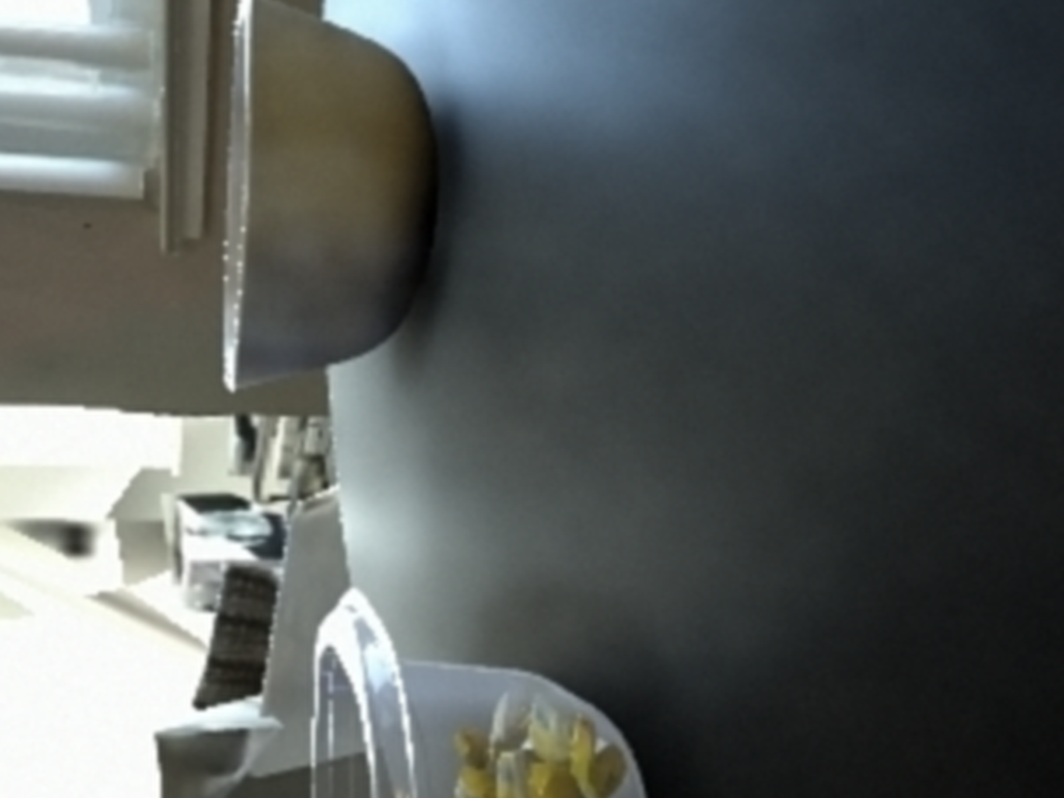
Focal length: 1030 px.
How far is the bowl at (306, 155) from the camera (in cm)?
39.6
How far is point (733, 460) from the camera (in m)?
0.193
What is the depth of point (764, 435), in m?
0.183
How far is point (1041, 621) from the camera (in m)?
0.124
